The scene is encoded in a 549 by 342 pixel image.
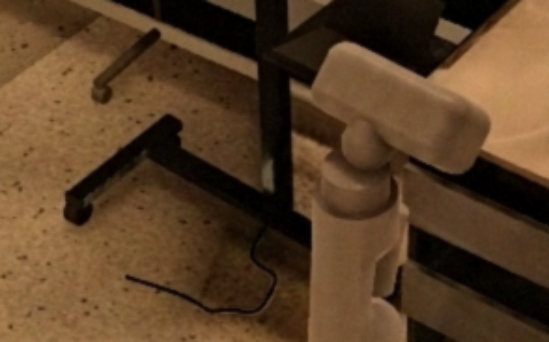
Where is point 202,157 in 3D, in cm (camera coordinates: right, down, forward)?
(-15.8, -2.9, 501.3)

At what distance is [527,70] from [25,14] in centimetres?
187.2

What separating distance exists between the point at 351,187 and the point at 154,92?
222.0 cm

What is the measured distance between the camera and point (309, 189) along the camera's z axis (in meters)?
4.93

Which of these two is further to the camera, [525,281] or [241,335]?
[241,335]

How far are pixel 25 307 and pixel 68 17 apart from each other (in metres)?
0.96

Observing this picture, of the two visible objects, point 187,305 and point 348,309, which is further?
point 187,305

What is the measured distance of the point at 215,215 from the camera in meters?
4.87

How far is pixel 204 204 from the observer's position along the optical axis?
16.078ft

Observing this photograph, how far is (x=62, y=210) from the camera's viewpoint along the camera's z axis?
489.9 cm

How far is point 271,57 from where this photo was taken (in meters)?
4.03

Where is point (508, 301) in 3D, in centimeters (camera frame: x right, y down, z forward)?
(42.3, 23.6, 408.7)

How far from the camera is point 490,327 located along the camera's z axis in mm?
3937

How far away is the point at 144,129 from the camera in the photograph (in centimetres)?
508.9

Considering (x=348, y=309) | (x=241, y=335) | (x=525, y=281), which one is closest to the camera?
(x=348, y=309)

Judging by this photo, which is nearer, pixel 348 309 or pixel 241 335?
pixel 348 309

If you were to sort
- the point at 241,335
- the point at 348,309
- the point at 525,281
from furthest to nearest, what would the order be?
1. the point at 241,335
2. the point at 525,281
3. the point at 348,309

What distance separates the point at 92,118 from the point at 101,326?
65.2cm

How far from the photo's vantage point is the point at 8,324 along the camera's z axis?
464.9cm

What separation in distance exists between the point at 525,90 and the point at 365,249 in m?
0.85

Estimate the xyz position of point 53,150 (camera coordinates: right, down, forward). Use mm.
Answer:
(-488, -45, 5045)

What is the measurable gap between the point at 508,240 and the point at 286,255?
42.12 inches

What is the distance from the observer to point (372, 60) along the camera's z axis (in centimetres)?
301.8
